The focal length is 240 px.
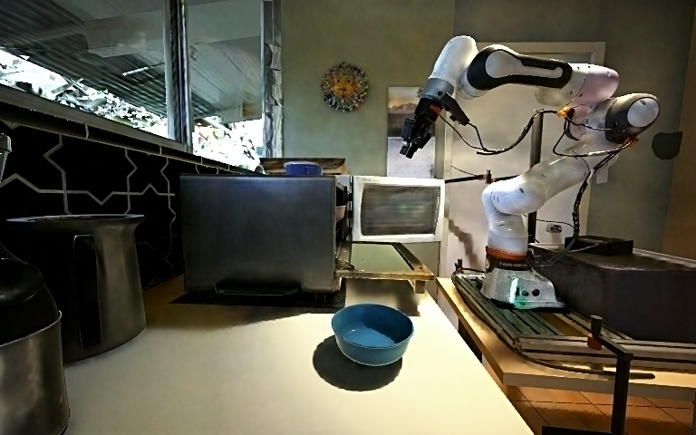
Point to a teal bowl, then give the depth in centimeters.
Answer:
[367, 323], 38.5 centimeters

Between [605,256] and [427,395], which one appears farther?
[605,256]

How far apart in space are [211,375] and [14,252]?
33.2 cm

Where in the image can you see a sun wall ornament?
(343, 92)

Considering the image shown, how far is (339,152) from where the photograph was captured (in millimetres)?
1545

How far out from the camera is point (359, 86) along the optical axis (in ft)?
4.834

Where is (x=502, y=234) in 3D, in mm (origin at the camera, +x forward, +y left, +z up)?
(744, -487, -53)

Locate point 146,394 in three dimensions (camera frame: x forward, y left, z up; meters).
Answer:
(0.254, 0.217, -0.191)

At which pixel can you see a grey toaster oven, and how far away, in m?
(246,249), 0.455 m

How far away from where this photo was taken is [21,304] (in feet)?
0.609

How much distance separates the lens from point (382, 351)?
28.2cm

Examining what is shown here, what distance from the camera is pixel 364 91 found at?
58.42 inches

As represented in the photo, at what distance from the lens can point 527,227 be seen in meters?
1.079

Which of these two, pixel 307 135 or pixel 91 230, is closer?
pixel 91 230

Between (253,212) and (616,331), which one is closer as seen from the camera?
(253,212)

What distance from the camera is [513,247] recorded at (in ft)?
2.393

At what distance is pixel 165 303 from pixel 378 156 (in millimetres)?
1335

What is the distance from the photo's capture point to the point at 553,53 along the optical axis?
4.740 ft

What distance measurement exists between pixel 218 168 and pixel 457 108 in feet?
2.537

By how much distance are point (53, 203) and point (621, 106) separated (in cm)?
121.4
